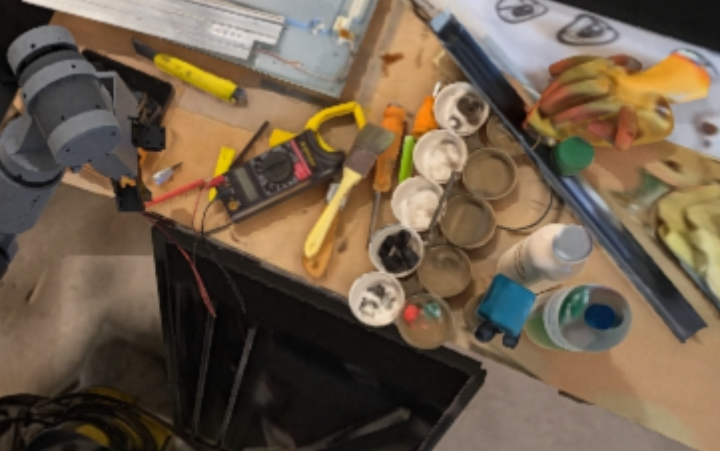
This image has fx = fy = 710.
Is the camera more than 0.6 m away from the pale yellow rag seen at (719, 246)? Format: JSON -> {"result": true}
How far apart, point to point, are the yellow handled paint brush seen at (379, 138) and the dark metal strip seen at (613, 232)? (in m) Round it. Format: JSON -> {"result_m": 0.33}
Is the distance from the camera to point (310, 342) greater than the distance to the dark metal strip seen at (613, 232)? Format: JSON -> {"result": true}
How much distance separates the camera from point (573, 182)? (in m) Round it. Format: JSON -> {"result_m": 1.03}
